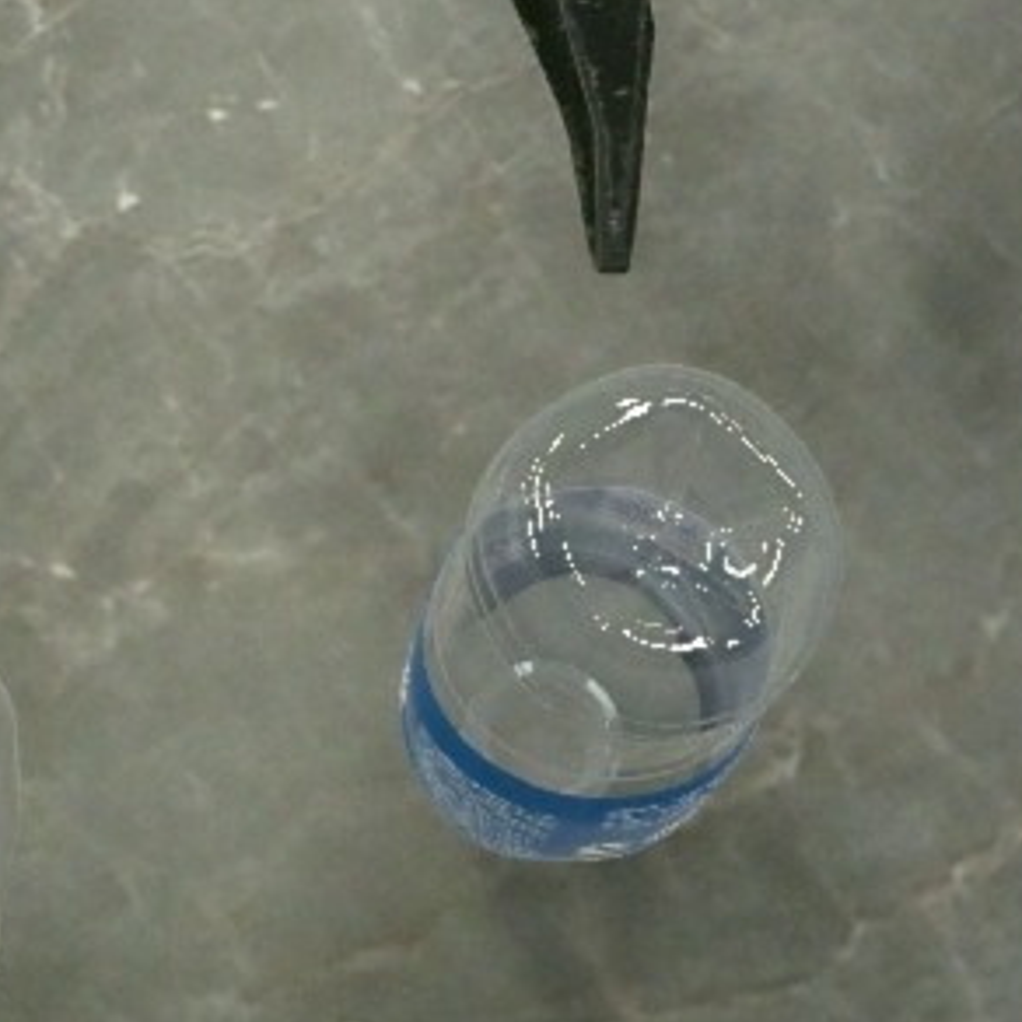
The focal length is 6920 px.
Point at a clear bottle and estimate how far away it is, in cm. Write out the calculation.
Position in the image: (530, 631)
Opposite edges: (467, 514), (759, 721)
Size in the image = sqrt((759 - 467)^2 + (721 - 514)^2) = 358 px
True size ≈ 6.2 cm
Depth = focal length * true size / size in the image = 6920 * 6.2 / 358 = 119.8 cm
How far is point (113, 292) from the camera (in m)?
1.411
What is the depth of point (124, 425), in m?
1.405
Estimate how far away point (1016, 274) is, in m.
1.430
